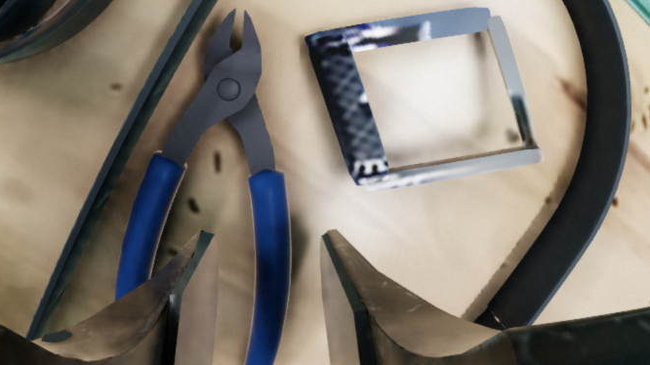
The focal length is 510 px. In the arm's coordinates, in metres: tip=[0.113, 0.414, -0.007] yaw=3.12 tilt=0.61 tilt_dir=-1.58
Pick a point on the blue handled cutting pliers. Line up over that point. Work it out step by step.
Blue handled cutting pliers: at (223, 74)
Going straight down, the gripper lands at: (265, 218)
Gap right in the picture ≈ -0.011 m
Gap up in the picture ≈ 0.042 m
Picture right, in the arm's axes = (cos(yaw), sin(yaw)) = (cos(3.12), sin(3.12)) = (-1.000, 0.022)
Picture up, in the arm's axes = (-sin(yaw), cos(yaw)) = (-0.022, -1.000)
Move = gap right × picture right + gap up × picture up = -0.011 × (-1.000, 0.022) + 0.042 × (-0.022, -1.000) = (0.010, -0.042) m
New position = tip + move = (0.113, 0.414) + (0.010, -0.042) = (0.123, 0.372) m
Distance to move = √(0.010² + (-0.042)²) = 0.043 m
Lined up before moving (within 0.02 m)? 0.043 ≥ 0.02, so no
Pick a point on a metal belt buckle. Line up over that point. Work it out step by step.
Metal belt buckle: at (364, 143)
Going straight down, the gripper lands at: (265, 218)
Gap right in the picture ≈ 0.029 m
Gap up in the picture ≈ 0.022 m
Picture right, in the arm's axes = (cos(yaw), sin(yaw)) = (cos(3.12), sin(3.12)) = (-1.000, 0.022)
Picture up, in the arm's axes = (-sin(yaw), cos(yaw)) = (-0.022, -1.000)
Move = gap right × picture right + gap up × picture up = 0.029 × (-1.000, 0.022) + 0.022 × (-0.022, -1.000) = (-0.029, -0.021) m
New position = tip + move = (0.113, 0.414) + (-0.029, -0.021) = (0.084, 0.393) m
Distance to move = √((-0.029)² + (-0.021)²) = 0.036 m
Lined up before moving (within 0.02 m)? 0.036 ≥ 0.02, so no
